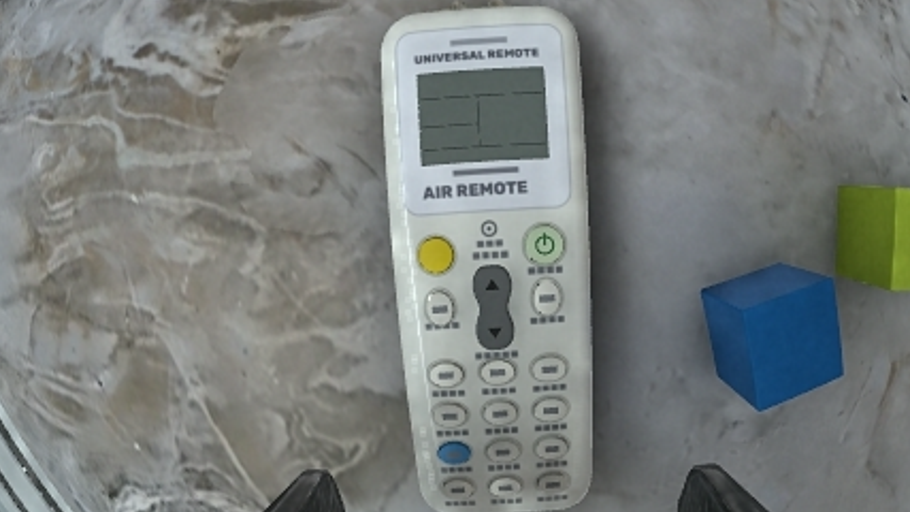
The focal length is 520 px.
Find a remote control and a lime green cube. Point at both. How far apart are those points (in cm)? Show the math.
Remote control: pixel (501, 274), depth ≈ 11.9 cm
Lime green cube: pixel (885, 229), depth ≈ 12.1 cm
Gap in the image plane ≈ 11.0 cm
Depth gap = 12.1 - 11.9 = 0.2 cm
Distance = √(gap in the image plane² + depth gap²) = √(11.0² + 0.2²) = 11.0 cm
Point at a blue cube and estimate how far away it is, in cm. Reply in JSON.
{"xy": [766, 325], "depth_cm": 12.1}
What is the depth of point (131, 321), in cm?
14.5
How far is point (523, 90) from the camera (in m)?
0.111
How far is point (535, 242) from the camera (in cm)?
11.8
